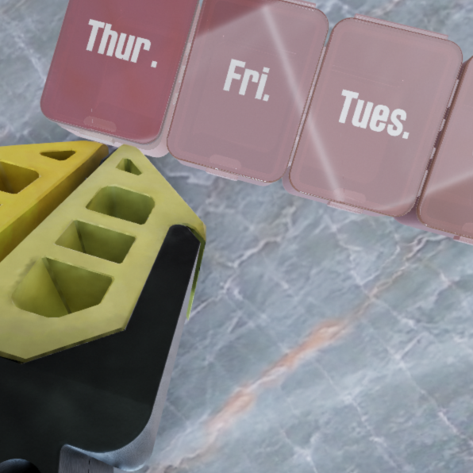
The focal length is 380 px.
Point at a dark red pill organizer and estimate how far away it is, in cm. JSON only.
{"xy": [357, 100], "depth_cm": 8.1}
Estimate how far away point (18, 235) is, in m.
0.062
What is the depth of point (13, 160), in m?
0.074
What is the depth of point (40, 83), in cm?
11.1
